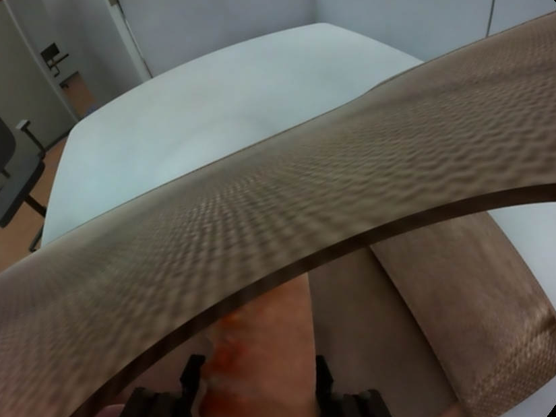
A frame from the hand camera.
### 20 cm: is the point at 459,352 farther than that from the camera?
no

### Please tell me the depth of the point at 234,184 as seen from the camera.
approx. 7.3 cm

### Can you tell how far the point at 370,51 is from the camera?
approx. 32.5 cm

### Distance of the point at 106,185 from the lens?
approx. 22.7 cm

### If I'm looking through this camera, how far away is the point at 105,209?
approx. 20.6 cm

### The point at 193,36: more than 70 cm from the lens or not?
no

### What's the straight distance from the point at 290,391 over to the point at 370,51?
approx. 43.4 cm

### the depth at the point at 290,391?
approx. 6.3 cm

